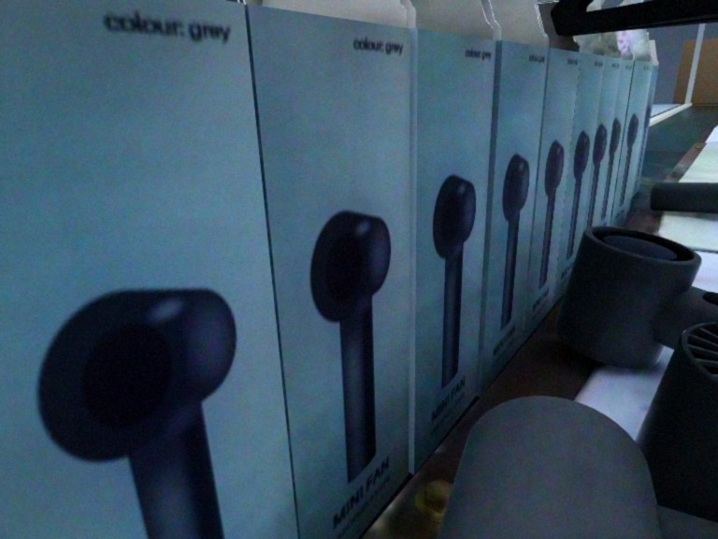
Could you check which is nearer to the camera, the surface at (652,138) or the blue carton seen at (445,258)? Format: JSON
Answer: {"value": "blue carton seen at (445,258)"}
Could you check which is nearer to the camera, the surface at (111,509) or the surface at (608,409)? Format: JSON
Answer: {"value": "surface at (111,509)"}
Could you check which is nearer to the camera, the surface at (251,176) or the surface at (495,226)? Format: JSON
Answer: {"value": "surface at (251,176)"}
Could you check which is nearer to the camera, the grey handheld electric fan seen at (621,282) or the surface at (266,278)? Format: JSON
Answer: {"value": "surface at (266,278)"}
